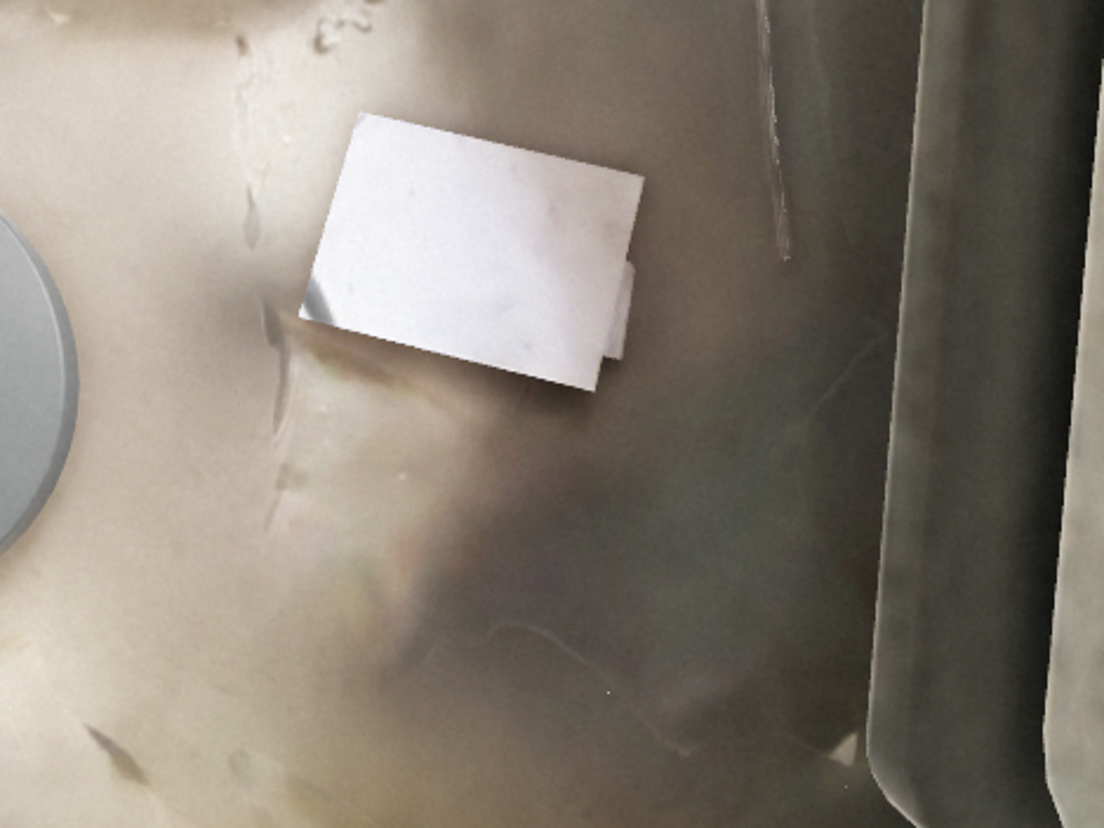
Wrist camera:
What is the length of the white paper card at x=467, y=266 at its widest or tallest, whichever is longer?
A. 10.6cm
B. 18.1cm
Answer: A
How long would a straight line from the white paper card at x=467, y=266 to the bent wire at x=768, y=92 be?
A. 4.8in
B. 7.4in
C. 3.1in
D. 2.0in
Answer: A
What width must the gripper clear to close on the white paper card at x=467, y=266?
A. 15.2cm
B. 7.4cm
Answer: B
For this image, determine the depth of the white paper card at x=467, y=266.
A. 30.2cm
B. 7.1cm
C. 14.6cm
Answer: A
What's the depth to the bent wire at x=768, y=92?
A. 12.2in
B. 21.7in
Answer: A
